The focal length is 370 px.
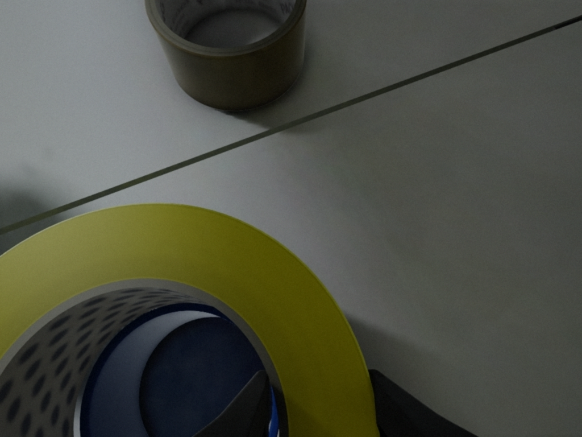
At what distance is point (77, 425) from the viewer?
176 millimetres

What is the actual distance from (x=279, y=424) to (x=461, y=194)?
170 millimetres

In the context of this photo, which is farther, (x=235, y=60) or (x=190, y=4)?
(x=190, y=4)

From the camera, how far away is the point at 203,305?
147 millimetres

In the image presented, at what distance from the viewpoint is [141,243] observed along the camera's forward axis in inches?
4.25

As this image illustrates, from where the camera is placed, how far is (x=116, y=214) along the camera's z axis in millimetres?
111

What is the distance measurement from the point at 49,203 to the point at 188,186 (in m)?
0.08

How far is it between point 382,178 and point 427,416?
0.521 ft

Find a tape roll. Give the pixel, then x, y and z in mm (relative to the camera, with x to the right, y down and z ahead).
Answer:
(244, 83), at (-26, -75, 205)

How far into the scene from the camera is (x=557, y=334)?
19.1cm

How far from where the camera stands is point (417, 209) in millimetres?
211

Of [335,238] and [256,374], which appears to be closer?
[256,374]

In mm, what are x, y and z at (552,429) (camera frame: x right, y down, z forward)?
(126, 101, 177)

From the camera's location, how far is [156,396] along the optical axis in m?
0.18

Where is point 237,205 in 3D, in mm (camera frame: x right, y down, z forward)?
(-30, -7, 211)

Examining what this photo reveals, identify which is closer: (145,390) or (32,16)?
(145,390)

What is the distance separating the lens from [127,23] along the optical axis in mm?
249

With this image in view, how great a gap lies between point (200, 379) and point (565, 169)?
0.24 m
